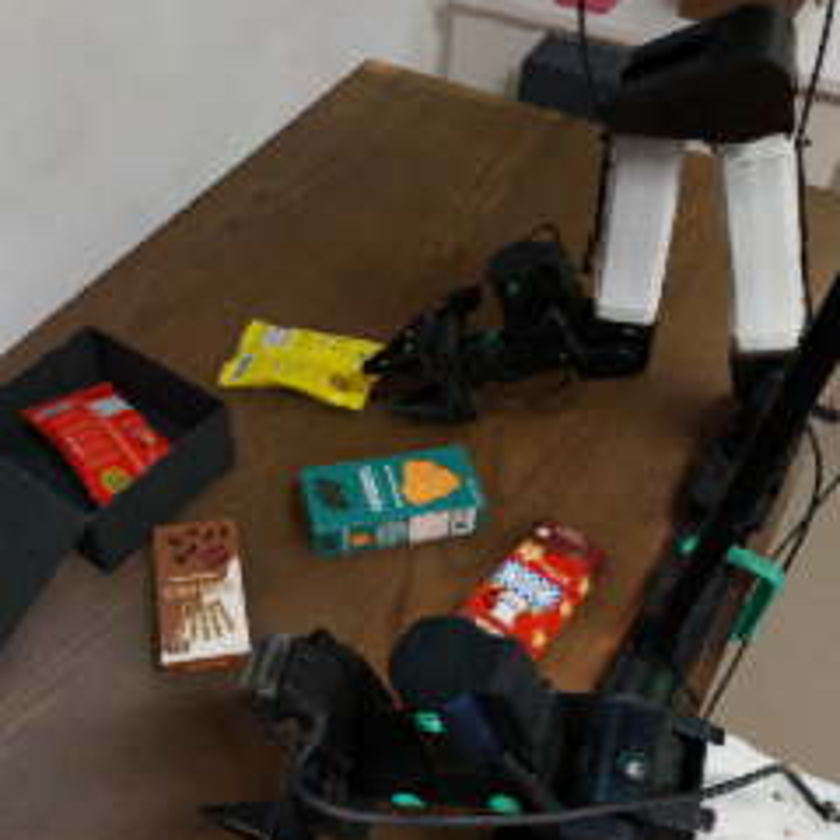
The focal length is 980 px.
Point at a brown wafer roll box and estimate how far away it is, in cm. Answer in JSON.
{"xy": [194, 635], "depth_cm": 83.9}
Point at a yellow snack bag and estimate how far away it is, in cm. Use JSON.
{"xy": [341, 383], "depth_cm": 104.5}
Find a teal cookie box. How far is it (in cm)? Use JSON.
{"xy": [351, 516], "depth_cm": 90.1}
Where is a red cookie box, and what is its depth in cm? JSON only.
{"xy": [544, 589], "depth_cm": 84.8}
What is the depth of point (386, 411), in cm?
103.0
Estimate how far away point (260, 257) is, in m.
1.221
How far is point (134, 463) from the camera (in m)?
0.961
